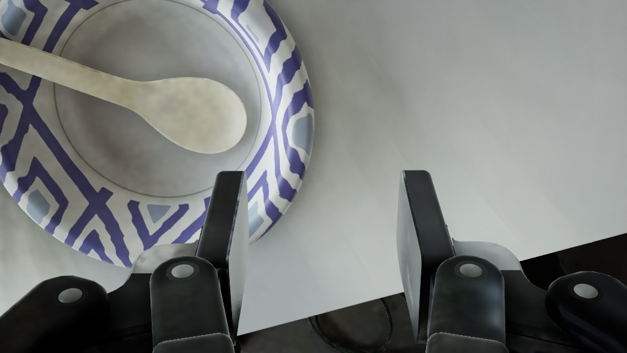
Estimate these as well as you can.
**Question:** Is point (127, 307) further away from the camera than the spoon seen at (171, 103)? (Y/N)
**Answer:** N.

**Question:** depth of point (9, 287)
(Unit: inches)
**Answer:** Somewhere near 15.2 inches.

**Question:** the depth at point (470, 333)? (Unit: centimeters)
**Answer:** About 11.0 centimeters.

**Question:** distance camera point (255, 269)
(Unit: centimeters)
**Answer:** It's 37.3 centimeters away.

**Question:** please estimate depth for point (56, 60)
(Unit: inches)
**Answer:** The camera is 12.0 inches from point (56, 60).

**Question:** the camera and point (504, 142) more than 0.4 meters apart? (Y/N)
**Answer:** N.

